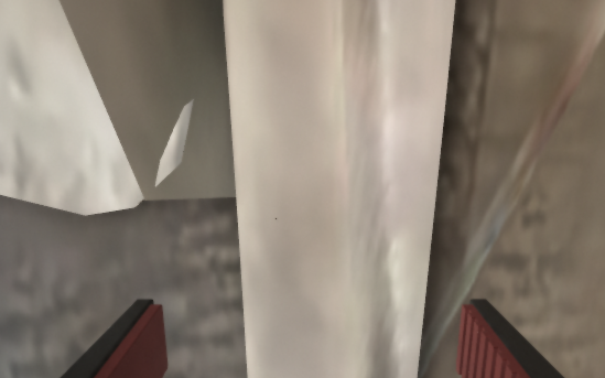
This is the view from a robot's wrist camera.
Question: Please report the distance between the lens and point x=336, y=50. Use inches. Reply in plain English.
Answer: Point x=336, y=50 appears at a camera distance of 4.5 in.

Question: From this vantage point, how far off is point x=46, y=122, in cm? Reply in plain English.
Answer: The depth of point x=46, y=122 is 12.5 cm.

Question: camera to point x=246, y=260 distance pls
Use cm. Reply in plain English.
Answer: From the lens, point x=246, y=260 is about 13.0 cm away.

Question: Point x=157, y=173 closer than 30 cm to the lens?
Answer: Yes

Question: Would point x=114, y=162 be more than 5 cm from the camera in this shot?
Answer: Yes

